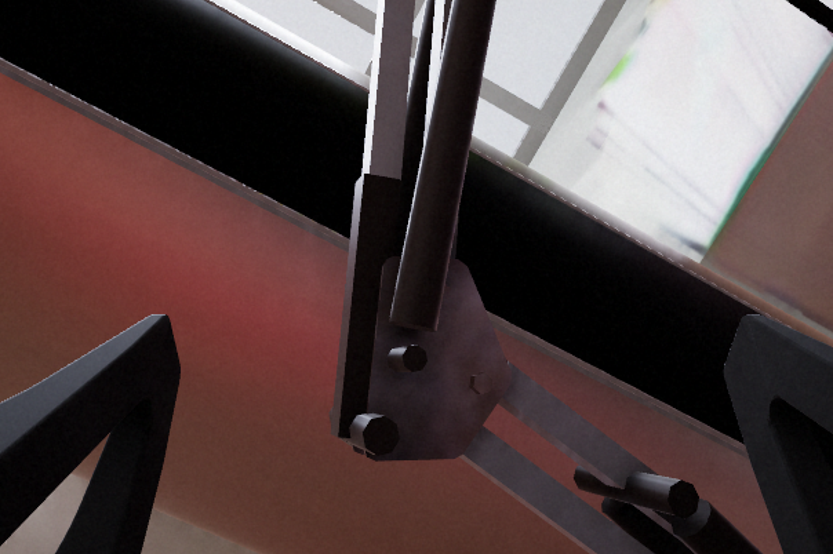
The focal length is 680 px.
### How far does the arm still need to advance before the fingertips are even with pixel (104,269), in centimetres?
19.5 centimetres.

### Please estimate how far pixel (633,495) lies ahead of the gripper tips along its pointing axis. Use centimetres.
2.1 centimetres.

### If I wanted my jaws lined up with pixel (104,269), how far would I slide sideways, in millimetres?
160 millimetres left.

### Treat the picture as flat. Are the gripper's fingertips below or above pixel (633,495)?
Above.

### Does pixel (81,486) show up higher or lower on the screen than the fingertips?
Lower.

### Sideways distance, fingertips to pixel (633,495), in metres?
0.052 metres right.

